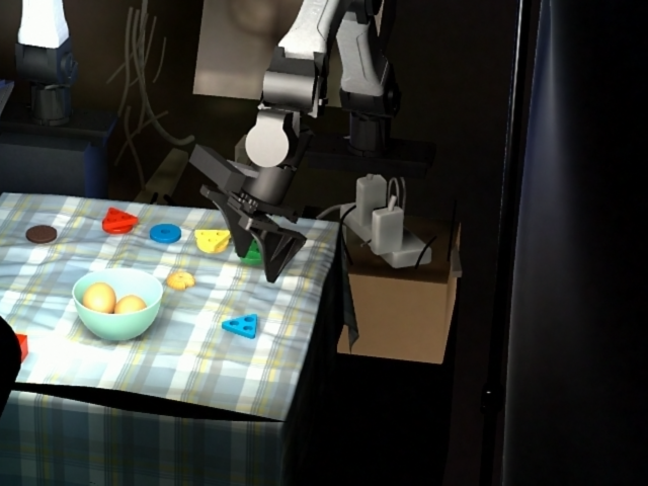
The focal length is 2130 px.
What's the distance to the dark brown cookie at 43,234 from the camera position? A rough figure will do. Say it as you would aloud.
three hundred one centimetres
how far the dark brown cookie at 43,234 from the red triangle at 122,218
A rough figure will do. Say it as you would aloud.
eleven centimetres
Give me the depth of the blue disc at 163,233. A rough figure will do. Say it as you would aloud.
three hundred two centimetres
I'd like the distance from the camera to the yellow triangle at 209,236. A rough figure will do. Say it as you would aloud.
three hundred centimetres
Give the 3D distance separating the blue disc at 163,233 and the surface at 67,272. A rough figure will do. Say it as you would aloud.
sixteen centimetres
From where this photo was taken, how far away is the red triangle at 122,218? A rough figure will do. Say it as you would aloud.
three hundred four centimetres
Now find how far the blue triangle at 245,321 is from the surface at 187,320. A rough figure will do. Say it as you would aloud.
eight centimetres
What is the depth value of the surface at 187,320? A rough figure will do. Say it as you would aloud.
two hundred eighty-three centimetres
